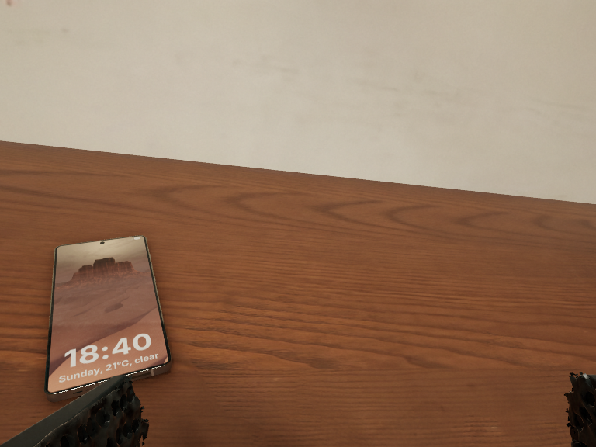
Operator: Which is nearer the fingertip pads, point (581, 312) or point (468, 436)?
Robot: point (468, 436)
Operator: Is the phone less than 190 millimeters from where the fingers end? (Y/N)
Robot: N
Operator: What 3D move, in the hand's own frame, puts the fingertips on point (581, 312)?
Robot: right 255 millimeters; down 192 millimeters; forward 313 millimeters
